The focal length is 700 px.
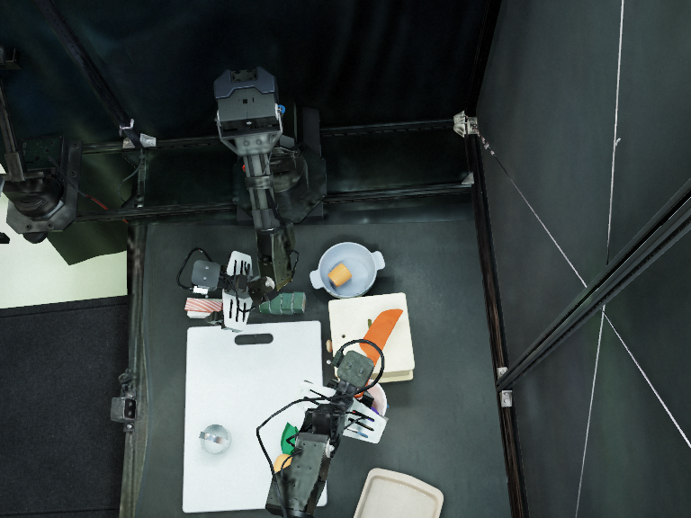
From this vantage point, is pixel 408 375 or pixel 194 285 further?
pixel 408 375

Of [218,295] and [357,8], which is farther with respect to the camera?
[218,295]

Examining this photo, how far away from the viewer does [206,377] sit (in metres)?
1.428

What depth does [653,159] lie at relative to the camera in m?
0.641

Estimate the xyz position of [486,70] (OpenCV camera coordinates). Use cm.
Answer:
(28.3, -37.9, 141.2)

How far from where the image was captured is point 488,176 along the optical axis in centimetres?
146.9

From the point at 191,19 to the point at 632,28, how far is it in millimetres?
964

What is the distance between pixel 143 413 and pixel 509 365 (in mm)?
737

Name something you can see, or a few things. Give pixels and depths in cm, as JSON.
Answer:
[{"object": "toy salmon slice", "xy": [206, 304], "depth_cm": 145.0}, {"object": "metal cookie cutter", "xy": [219, 441], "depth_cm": 131.9}]

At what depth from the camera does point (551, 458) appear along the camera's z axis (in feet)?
3.586

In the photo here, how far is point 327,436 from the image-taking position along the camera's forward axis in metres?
0.986

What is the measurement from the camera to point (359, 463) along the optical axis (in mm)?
1363

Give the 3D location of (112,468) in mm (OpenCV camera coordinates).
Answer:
(-502, 451, 1516)

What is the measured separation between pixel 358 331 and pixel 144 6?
0.726m

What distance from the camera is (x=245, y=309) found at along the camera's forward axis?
133.2 cm

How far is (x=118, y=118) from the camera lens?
1479 mm

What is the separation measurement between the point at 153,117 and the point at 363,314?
0.637m
